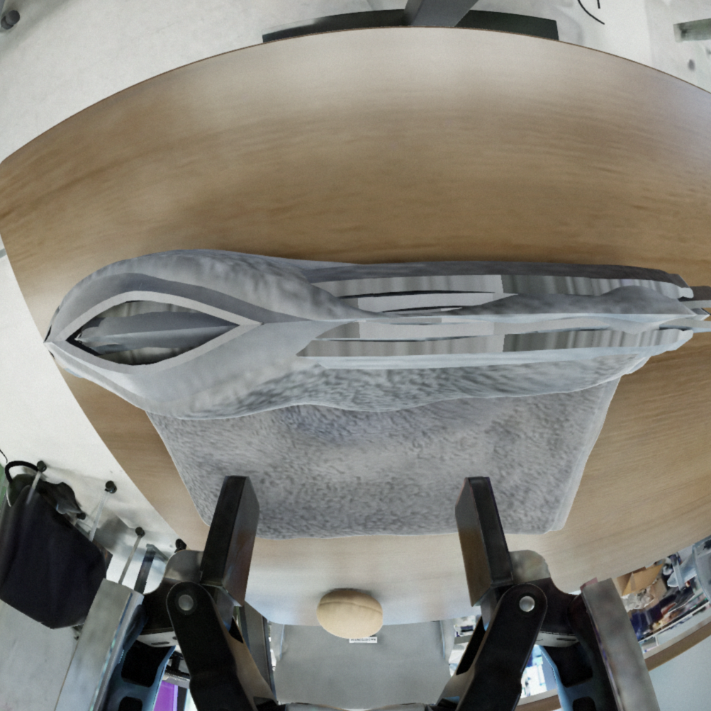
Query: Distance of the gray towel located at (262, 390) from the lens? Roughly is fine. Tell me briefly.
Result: I'd say 7cm.
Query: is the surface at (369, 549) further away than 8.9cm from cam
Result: yes
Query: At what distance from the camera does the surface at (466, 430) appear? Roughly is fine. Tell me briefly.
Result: It's about 11cm away.
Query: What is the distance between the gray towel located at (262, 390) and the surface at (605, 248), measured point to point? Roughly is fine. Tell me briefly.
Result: Just about 11cm.
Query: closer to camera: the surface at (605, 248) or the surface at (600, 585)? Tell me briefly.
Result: It's the surface at (600, 585).
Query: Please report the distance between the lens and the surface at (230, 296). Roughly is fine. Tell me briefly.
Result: About 6cm from the camera.
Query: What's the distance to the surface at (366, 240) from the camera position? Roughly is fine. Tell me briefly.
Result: It's about 10cm away.
